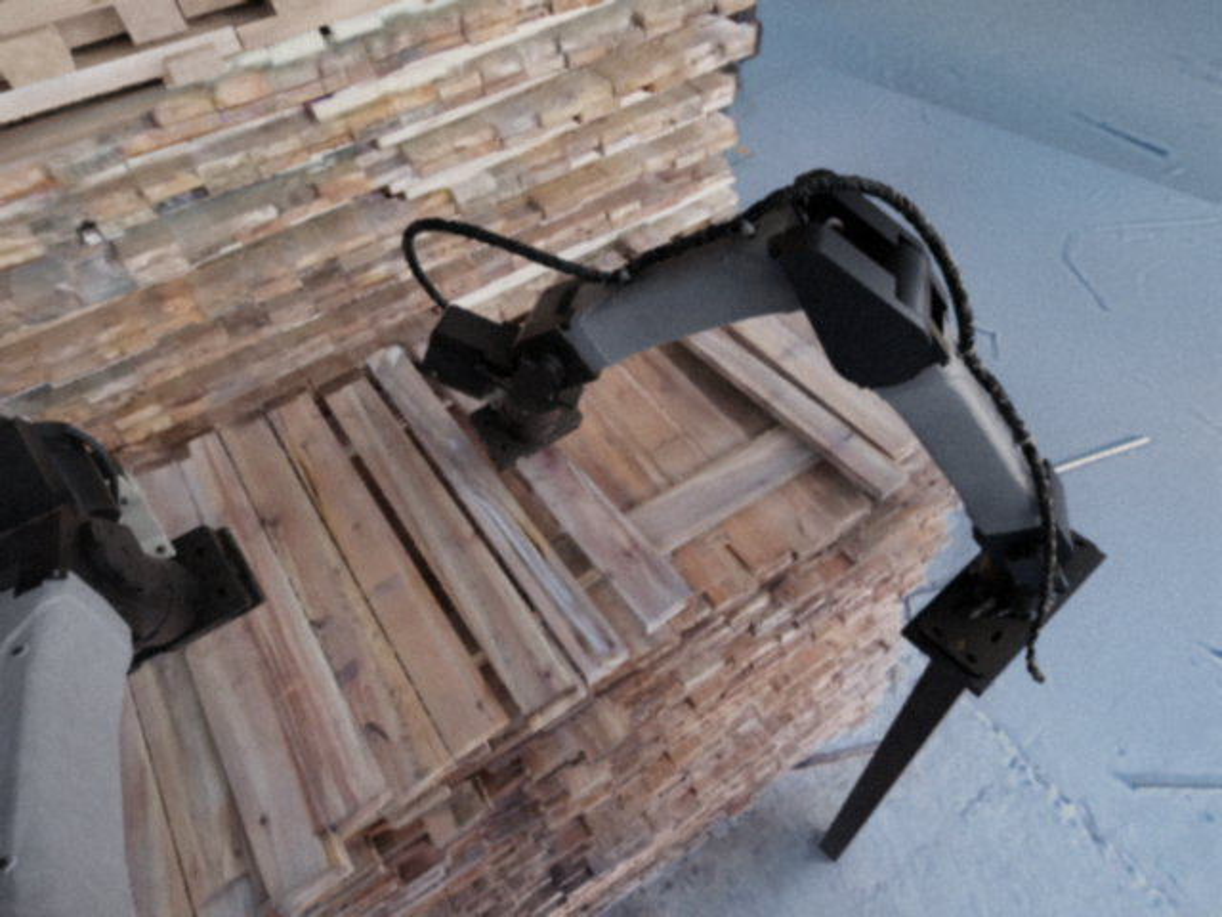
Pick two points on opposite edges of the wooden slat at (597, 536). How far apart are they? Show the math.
Physical size ≈ 5.7 cm
Endpoints: (580, 551), (622, 516)
Apparent size = sqrt((622 - 580)^2 + (551 - 516)^2) = 55 px
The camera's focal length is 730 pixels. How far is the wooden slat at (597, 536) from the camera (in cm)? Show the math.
Distance = focal length * physical size / apparent size = 730 * 5.7 / 55 = 75.7 cm
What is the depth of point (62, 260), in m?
0.743
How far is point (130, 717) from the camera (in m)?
0.656
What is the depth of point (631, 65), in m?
0.908
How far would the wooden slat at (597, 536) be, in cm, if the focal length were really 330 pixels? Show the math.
Distance = focal length * physical size / apparent size = 330 * 5.7 / 55 = 34.2 cm
